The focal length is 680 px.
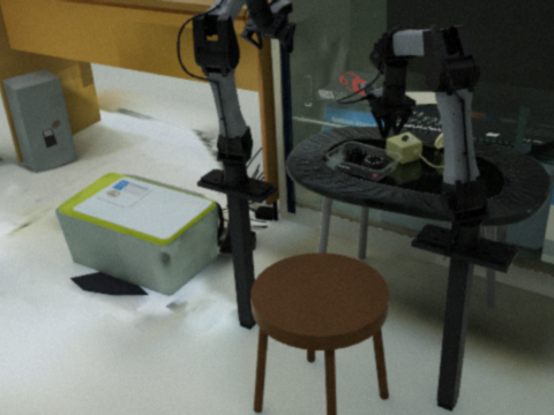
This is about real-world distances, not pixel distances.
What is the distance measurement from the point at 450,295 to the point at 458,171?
30.9 centimetres

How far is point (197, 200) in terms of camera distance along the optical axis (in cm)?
228.2

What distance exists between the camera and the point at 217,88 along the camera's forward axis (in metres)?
1.64

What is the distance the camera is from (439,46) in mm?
1339

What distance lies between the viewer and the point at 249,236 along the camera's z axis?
1905 millimetres

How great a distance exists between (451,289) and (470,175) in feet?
0.93

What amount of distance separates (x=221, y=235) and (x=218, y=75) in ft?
3.14

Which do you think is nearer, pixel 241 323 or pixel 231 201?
pixel 231 201

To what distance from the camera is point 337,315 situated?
1511 mm

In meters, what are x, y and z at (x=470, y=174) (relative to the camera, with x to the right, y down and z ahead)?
(0.404, -0.069, 1.443)

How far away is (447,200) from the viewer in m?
1.45

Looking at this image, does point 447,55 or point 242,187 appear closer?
point 447,55

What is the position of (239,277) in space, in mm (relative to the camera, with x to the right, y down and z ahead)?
(-108, 201, 1954)

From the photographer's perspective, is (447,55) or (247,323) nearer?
(447,55)

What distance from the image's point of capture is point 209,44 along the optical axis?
1586 millimetres

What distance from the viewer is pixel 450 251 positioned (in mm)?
1499

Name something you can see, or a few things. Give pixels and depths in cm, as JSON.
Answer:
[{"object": "grey-green storage box", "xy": [119, 231], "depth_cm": 214.4}, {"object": "small stool", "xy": [330, 294], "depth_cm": 157.7}, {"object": "clear plastic tray", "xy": [339, 157], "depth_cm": 194.8}, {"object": "flat black sheet", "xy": [95, 286], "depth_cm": 225.7}]

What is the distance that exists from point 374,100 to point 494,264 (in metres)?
0.53
